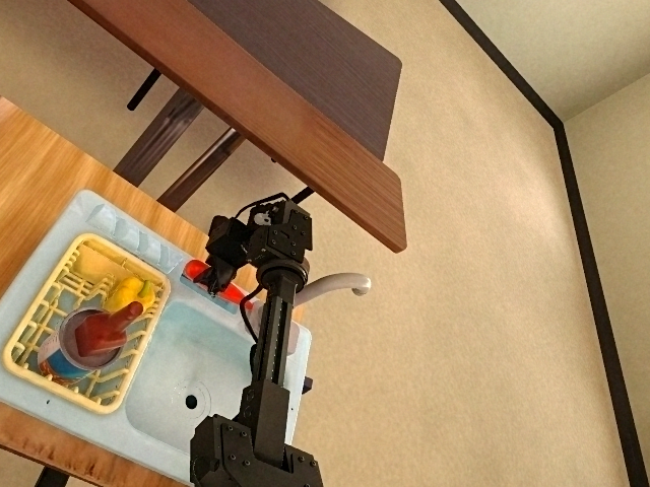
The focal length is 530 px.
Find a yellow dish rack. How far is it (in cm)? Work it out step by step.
Position in the image: (96, 259)
Edges: (53, 392), (124, 250)
Size in pixels = sqrt((124 - 53)^2 + (392 - 250)^2) = 159 px
Physical size: about 18.1 cm
Depth = focal length * physical size / size in pixels = 530 * 18.1 / 159 = 60.3 cm
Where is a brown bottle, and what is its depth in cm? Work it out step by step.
Position in the image: (103, 329)
Edges: (105, 312), (116, 347)
Size in pixels = sqrt((116 - 105)^2 + (347 - 312)^2) = 37 px
Physical size: about 3.6 cm
Depth = focal length * physical size / size in pixels = 530 * 3.6 / 37 = 51.6 cm
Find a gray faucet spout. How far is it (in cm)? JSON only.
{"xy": [347, 280], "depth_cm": 65.1}
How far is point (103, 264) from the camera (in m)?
0.623
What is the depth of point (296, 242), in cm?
52.3
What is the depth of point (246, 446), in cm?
37.0
